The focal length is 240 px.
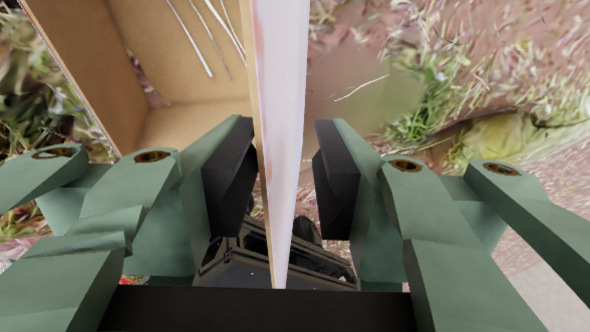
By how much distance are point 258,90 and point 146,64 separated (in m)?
0.581

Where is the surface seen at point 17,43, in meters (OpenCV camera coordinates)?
(-0.504, -0.221, 0.434)

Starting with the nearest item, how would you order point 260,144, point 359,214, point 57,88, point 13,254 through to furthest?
point 359,214 → point 260,144 → point 57,88 → point 13,254

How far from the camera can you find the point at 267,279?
20.54 inches

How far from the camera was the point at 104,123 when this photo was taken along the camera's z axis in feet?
1.212

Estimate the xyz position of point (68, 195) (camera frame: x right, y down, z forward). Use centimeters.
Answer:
(-4.3, 0.6, 4.5)

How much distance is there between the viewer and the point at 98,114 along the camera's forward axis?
1.173 feet

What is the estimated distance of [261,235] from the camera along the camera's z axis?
572 millimetres

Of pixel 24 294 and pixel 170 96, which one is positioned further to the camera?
pixel 170 96

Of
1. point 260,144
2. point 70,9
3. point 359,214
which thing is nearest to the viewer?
point 359,214

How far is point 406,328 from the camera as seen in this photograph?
0.94 inches

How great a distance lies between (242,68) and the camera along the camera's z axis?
570mm

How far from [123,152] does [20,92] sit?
0.830 ft

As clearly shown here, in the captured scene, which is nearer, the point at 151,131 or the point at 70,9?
the point at 70,9

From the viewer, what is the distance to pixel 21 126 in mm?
483

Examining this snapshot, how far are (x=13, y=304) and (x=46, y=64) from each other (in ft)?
2.195

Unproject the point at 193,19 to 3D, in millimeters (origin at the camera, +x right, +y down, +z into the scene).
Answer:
(-206, -295, 484)

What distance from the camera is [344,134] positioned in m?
0.081

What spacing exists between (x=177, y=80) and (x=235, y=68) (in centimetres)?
13.6

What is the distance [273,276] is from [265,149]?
10.9 centimetres

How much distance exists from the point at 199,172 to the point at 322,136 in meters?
0.042

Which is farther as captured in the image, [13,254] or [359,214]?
[13,254]

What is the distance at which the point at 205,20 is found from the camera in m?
0.490
